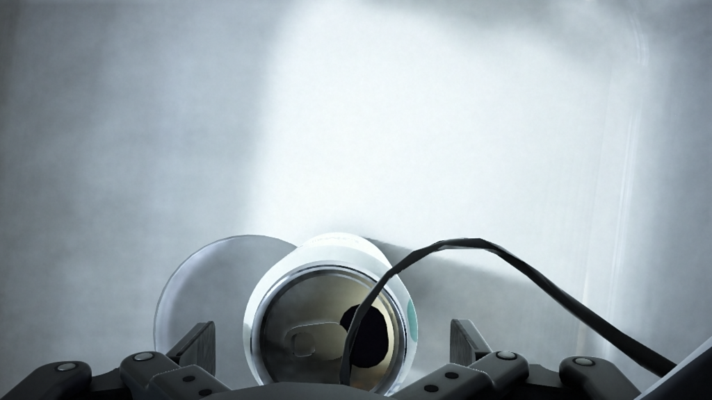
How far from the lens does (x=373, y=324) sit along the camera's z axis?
0.187 meters

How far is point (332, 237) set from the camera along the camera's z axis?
0.802 ft

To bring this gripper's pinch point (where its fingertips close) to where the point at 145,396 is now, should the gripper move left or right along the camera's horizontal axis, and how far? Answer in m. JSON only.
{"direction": "left", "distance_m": 0.042}

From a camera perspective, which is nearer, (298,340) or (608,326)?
(608,326)

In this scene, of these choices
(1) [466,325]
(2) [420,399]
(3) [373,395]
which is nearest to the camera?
(3) [373,395]

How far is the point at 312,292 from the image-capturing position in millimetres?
187

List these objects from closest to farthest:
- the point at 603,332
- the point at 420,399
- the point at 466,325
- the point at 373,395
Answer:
1. the point at 373,395
2. the point at 420,399
3. the point at 603,332
4. the point at 466,325

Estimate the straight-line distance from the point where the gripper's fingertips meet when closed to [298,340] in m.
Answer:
0.020

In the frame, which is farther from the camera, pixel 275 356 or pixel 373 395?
pixel 275 356

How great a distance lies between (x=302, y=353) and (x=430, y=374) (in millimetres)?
75

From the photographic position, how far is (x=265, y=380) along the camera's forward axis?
0.602 feet

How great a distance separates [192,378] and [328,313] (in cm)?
7.2

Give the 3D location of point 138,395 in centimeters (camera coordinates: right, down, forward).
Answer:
(-5.4, 4.8, 13.0)

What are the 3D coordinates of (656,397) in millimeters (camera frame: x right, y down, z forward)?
(9, 6, 17)

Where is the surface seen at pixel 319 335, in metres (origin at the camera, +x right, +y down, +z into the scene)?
(-0.013, 0.048, 0.186)

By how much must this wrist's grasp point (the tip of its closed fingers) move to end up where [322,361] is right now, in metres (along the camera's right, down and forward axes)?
(-0.004, 0.005, -0.016)

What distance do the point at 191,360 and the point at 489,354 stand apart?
3.52 inches

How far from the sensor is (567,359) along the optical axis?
5.50 inches

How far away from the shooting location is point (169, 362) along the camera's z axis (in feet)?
0.459

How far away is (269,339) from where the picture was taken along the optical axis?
0.187 metres

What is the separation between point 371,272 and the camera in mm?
190

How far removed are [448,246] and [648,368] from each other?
53 millimetres

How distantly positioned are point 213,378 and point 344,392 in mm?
63

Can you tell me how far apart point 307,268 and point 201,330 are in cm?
4.0

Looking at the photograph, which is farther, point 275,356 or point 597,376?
point 275,356

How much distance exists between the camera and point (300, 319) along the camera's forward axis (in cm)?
18.7
